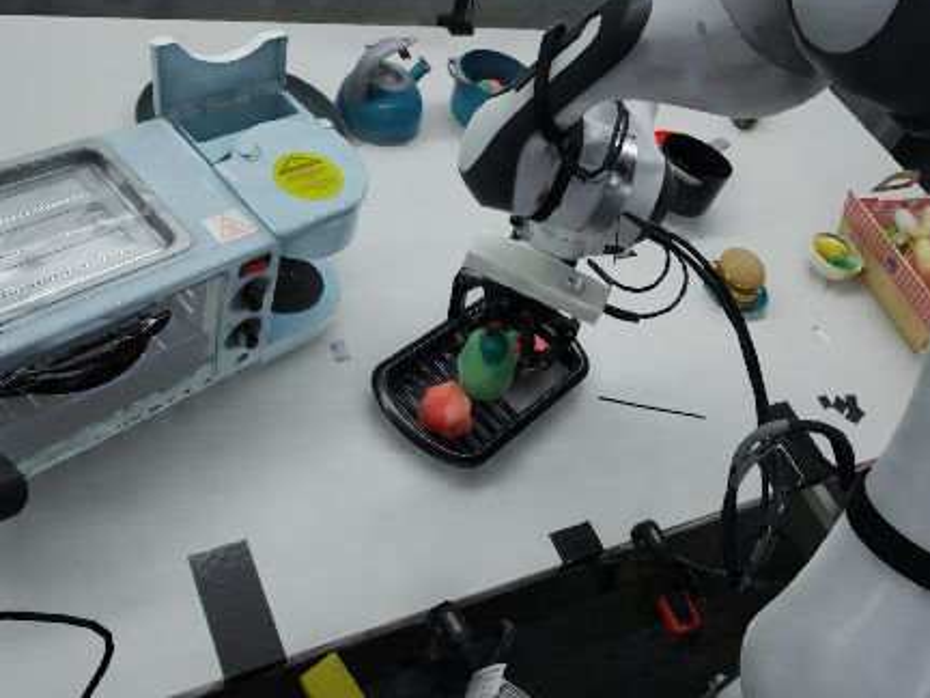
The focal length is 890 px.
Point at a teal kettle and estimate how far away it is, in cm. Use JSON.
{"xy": [382, 113], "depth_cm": 117.9}
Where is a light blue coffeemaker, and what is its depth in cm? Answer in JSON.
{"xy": [151, 354], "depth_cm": 74.8}
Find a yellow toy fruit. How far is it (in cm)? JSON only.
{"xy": [834, 253], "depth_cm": 130.7}
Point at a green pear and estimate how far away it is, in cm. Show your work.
Pixel: (487, 371)
Edge pixels: (473, 332), (498, 398)
Span in pixels = sqrt((498 - 473)^2 + (398 - 332)^2) = 71 px
Real span ≈ 7.7 cm
Depth = focal length * real span / span in pixels = 890 * 7.7 / 71 = 96.5 cm
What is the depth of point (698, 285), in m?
1.228
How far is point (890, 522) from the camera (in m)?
0.399
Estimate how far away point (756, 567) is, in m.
0.574
